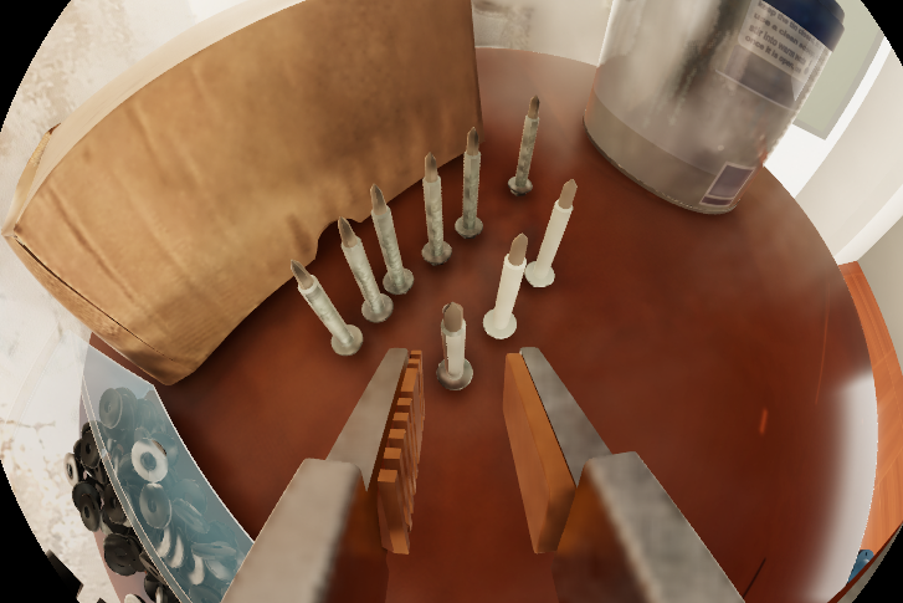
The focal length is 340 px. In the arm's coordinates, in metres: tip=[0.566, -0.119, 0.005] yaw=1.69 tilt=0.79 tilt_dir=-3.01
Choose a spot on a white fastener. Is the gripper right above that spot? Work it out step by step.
White fastener: pixel (555, 229)
Where the gripper would land: (461, 418)
Offset right in the picture ≈ 0.032 m
Offset up in the picture ≈ 0.056 m
Picture right, in the arm's axes = (cos(yaw), sin(yaw)) = (cos(1.69), sin(1.69)) = (-0.119, 0.993)
Picture up, in the arm's axes = (-sin(yaw), cos(yaw)) = (-0.993, -0.119)
Move = offset right × picture right + offset up × picture up = 0.032 × (-0.119, 0.993) + 0.056 × (-0.993, -0.119) = (-0.059, 0.025) m
Target = tip + move = (0.566, -0.119) + (-0.059, 0.025) = (0.507, -0.094) m
Distance to move = √((-0.059)² + 0.025²) = 0.064 m
Lined up (within 0.02 m)? 0.064 ≥ 0.02, so no
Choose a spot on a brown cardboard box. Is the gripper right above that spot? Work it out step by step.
Brown cardboard box: pixel (109, 207)
Where the gripper would land: (461, 418)
Offset right in the picture ≈ -0.114 m
Offset up in the picture ≈ 0.039 m
Picture right, in the arm's axes = (cos(yaw), sin(yaw)) = (cos(1.69), sin(1.69)) = (-0.119, 0.993)
Picture up, in the arm's axes = (-sin(yaw), cos(yaw)) = (-0.993, -0.119)
Move = offset right × picture right + offset up × picture up = -0.114 × (-0.119, 0.993) + 0.039 × (-0.993, -0.119) = (-0.025, -0.118) m
Target = tip + move = (0.566, -0.119) + (-0.025, -0.118) = (0.541, -0.237) m
Distance to move = √((-0.025)² + (-0.118)²) = 0.121 m
Lined up (within 0.02 m)? 0.121 ≥ 0.02, so no
